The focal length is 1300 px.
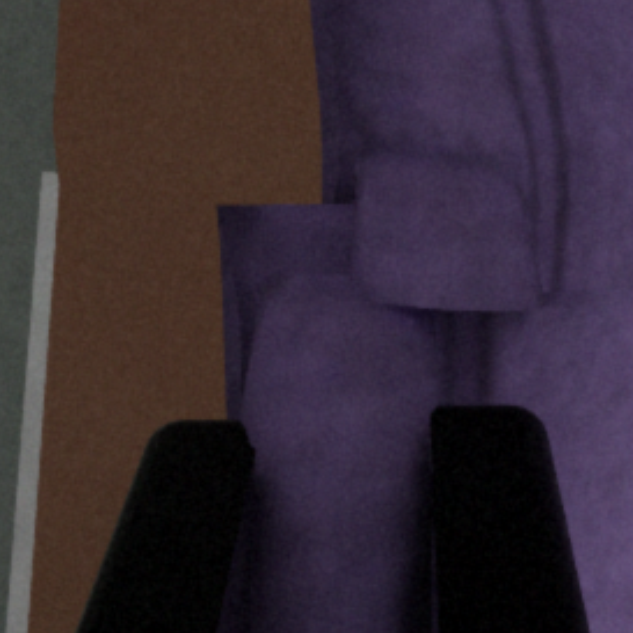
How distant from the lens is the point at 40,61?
50.82 inches

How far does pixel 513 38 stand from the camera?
0.095 m

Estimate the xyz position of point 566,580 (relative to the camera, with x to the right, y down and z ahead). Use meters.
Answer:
(0.011, 0.011, 0.054)

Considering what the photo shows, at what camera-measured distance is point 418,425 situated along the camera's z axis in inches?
2.62

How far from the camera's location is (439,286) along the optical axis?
7.1 centimetres

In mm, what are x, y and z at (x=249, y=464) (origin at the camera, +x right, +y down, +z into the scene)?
(-3, 7, 65)

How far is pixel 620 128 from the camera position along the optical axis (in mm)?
105

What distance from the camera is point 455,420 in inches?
2.63

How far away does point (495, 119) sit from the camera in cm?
8.7

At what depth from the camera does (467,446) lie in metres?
0.064

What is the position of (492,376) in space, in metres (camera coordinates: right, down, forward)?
(0.012, 0.004, 0.089)

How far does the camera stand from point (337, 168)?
84 mm
